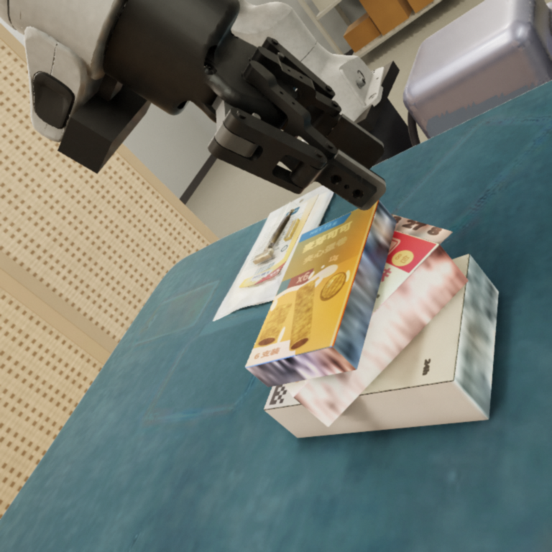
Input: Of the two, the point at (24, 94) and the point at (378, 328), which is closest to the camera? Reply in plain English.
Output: The point at (378, 328) is closer.
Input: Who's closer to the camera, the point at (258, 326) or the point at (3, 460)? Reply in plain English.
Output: The point at (258, 326) is closer to the camera.
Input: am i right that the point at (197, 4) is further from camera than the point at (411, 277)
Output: Nope.
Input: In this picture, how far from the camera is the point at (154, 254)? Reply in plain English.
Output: Depth: 1487 mm.
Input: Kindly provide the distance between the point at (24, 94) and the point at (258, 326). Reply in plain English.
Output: They're about 1046 mm apart.
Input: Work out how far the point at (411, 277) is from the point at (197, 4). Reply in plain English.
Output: 223 mm or so.
